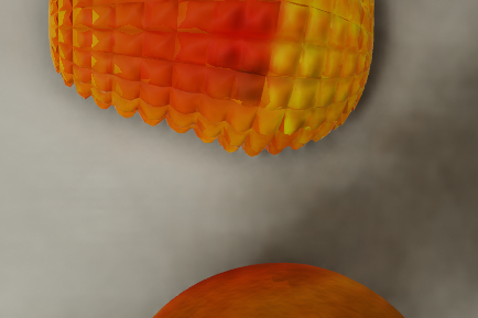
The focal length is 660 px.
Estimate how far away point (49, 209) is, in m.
0.15
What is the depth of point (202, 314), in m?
0.10
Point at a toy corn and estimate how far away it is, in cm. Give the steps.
Pixel: (236, 48)
Edges: (49, 46), (373, 16)
Span in the image = √((373 − 49)² + (46 − 16)²) = 325 px
True span ≈ 6.3 cm
Distance from the camera = focal length × true span / span in the image = 660 × 6.3 / 325 = 12.8 cm
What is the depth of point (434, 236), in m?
0.16
